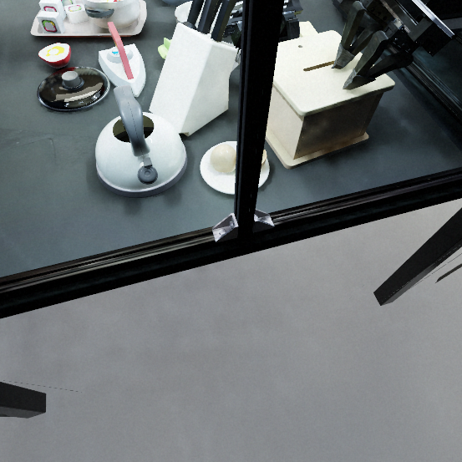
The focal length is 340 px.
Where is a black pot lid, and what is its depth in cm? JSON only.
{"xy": [62, 90], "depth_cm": 57.2}
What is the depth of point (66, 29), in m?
0.704
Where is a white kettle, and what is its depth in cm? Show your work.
Location: (134, 153)
Edges: (101, 132), (187, 160)
Apparent size = sqrt((187 - 101)^2 + (160 - 132)^2) = 90 px
Physical size: about 12.0 cm
Distance = focal length * physical size / apparent size = 340 * 12.0 / 90 = 45.3 cm
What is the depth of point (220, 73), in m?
0.505
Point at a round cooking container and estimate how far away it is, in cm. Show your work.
Location: (119, 13)
Edges: (84, 6), (138, 0)
Apparent size = sqrt((138 - 84)^2 + (6 - 0)^2) = 54 px
Physical size: about 10.7 cm
Distance = focal length * physical size / apparent size = 340 * 10.7 / 54 = 67.4 cm
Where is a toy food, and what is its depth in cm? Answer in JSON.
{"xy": [58, 60], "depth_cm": 60.5}
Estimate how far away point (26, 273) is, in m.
0.380
